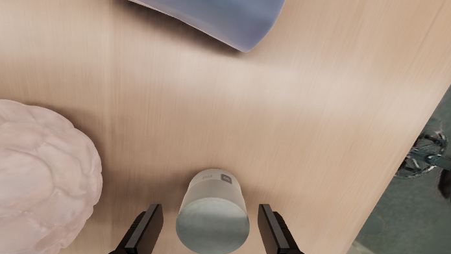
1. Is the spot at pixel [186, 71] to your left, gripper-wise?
Yep
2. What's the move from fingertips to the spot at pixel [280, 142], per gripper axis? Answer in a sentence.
Shift 0.06 meters to the right, 0.05 meters up and 0.03 meters forward.
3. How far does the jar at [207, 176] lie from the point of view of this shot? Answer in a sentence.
It's 0.13 meters away.
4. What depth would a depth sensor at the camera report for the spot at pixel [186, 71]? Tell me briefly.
Around 0.12 meters.
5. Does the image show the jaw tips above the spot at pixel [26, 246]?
Yep.
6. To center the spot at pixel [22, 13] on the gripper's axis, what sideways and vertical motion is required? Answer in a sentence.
To line the gripper up with the spot at pixel [22, 13] in its own frame, it should move 0.14 meters to the left and 0.15 meters up.
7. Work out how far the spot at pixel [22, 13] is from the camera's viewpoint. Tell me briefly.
Looks like 0.11 meters.
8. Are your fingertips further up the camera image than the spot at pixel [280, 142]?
Nope.
